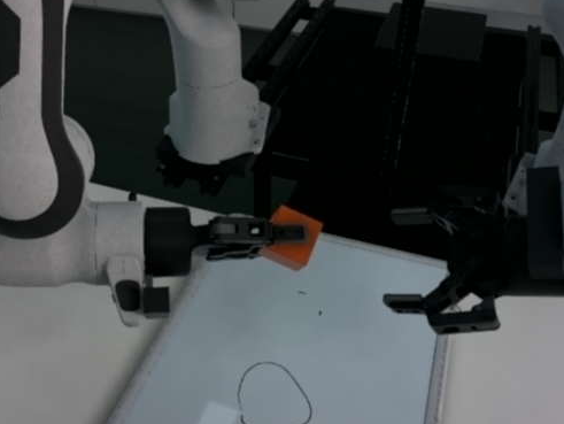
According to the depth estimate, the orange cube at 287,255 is 661mm from the camera.
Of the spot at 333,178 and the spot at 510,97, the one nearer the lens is the spot at 333,178.
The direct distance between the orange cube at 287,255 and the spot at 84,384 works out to 376mm.
